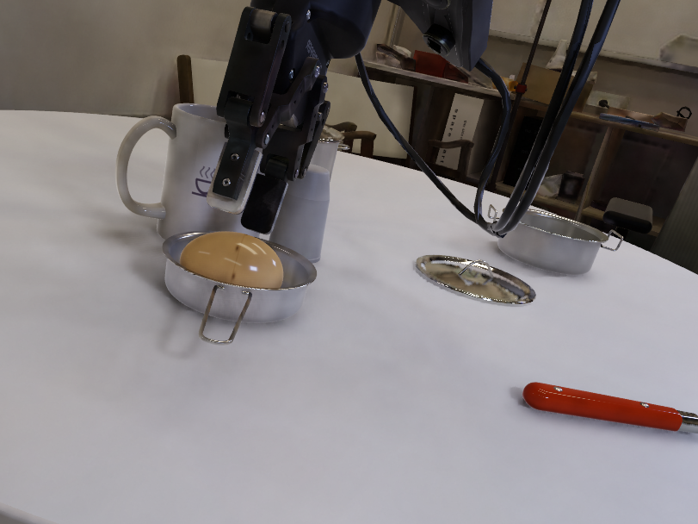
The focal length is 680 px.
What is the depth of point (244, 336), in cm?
38.9
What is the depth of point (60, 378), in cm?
31.1
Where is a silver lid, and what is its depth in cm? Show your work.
Location: (446, 271)
Opposite edges: (417, 258), (535, 297)
Size in the image = sqrt((535 - 417)**2 + (297 - 258)**2) = 124 px
Physical size ~ 10.0 cm
Depth = focal length * physical size / size in the image = 680 * 10.0 / 124 = 54.8 cm
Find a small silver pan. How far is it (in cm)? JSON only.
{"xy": [256, 308], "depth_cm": 39.8}
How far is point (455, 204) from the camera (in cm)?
47.0
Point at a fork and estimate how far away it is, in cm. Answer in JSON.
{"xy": [620, 414], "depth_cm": 37.0}
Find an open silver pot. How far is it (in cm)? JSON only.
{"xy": [559, 233], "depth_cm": 70.9}
